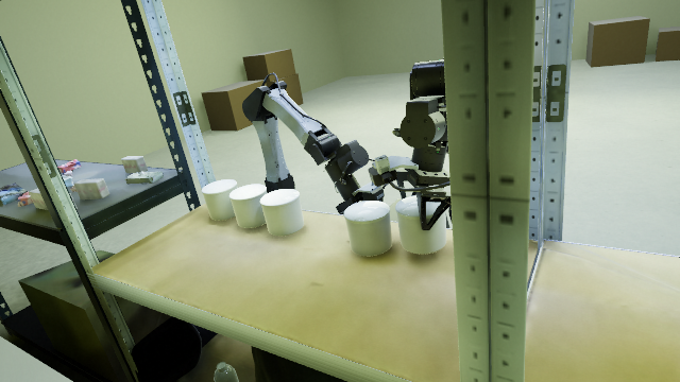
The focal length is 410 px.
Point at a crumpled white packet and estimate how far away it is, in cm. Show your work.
Position in the image: (148, 175)
Opposite edges: (127, 178), (163, 176)
Apparent span = √((163 - 127)² + (178 - 176)²) = 36 px
Actual span ≈ 9.3 cm
Depth = focal length · actual span / apparent span = 410 · 9.3 / 36 = 105.9 cm
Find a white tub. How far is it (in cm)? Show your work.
Position in the image: (362, 238)
Opposite edges: (349, 239), (391, 233)
Apparent span = √((391 - 349)² + (239 - 233)²) = 42 px
Actual span ≈ 8.5 cm
Depth = focal length · actual span / apparent span = 410 · 8.5 / 42 = 83.0 cm
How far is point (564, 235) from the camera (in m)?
1.66
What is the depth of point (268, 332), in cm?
65.5
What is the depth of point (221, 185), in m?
1.07
